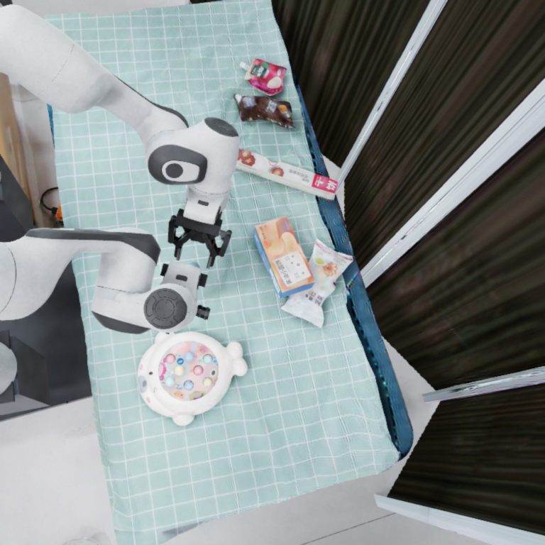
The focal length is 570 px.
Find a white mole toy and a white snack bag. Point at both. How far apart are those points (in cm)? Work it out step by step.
White mole toy: pixel (173, 362), depth ~ 134.7 cm
White snack bag: pixel (313, 299), depth ~ 145.5 cm
Gap in the image plane ~ 36.9 cm
Depth gap = 145.5 - 134.7 = 10.8 cm
Total distance = sqrt(gap in the image plane**2 + depth gap**2) = sqrt(36.9**2 + 10.8**2) = 38.4 cm
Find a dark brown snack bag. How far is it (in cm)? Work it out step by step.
Pixel: (254, 106)
Edges: (237, 105), (292, 115)
Size in pixels = sqrt((292 - 237)**2 + (115 - 105)**2) = 56 px
Actual size ~ 16.2 cm
Distance from the camera = focal length * actual size / size in pixels = 570 * 16.2 / 56 = 164.9 cm
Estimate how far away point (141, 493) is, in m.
1.29
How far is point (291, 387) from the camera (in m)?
1.41
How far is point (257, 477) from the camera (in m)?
1.33
